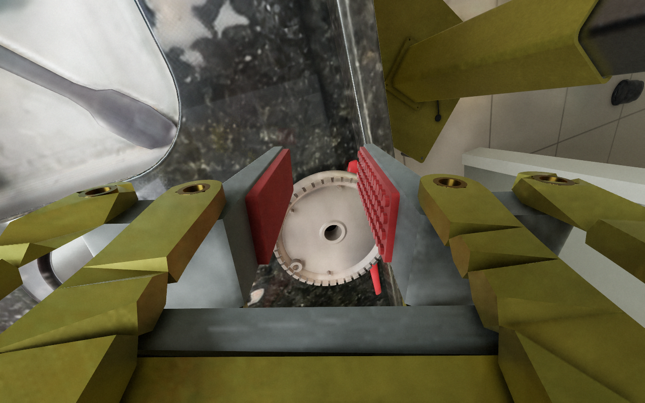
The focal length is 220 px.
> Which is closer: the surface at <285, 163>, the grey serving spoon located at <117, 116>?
the surface at <285, 163>
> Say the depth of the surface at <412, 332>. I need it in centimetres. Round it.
approx. 2 centimetres
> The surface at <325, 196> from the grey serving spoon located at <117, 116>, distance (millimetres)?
approx. 243 millimetres
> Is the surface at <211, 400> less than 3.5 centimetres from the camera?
yep
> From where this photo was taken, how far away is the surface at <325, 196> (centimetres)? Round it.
approx. 19 centimetres
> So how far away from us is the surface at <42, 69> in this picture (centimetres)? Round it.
approx. 21 centimetres
